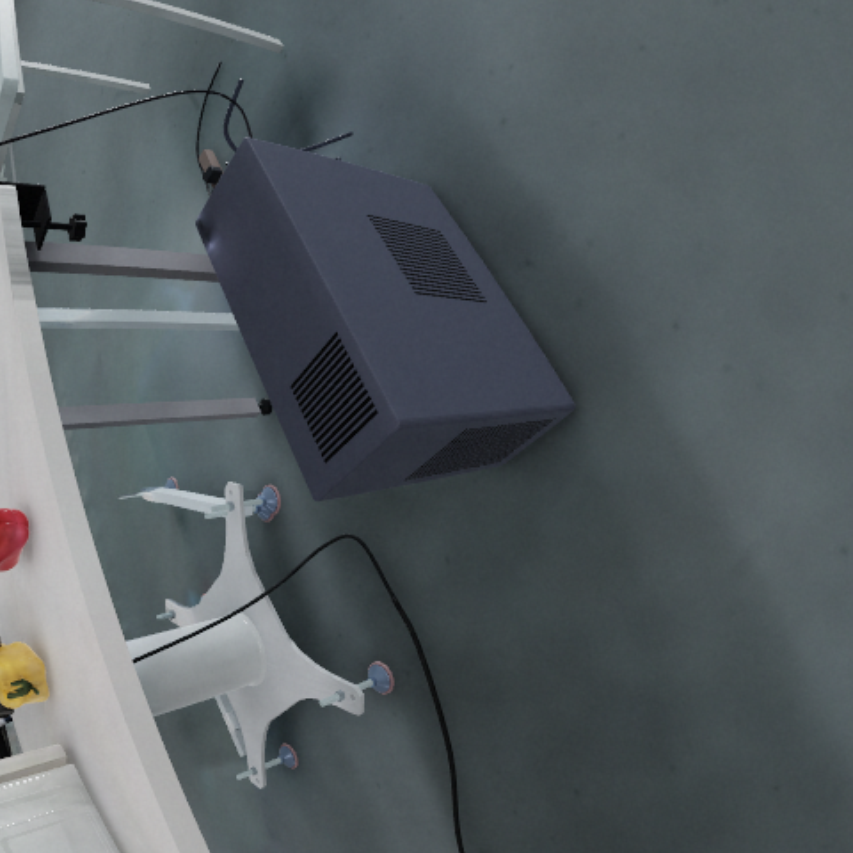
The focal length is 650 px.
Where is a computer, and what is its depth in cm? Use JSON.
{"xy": [384, 365], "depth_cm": 73.1}
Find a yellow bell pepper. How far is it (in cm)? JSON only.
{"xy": [9, 669], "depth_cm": 62.5}
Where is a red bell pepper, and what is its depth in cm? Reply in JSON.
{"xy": [7, 528], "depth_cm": 61.4}
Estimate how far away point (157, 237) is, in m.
2.002
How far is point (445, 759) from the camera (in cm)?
118.5
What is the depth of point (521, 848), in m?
1.036
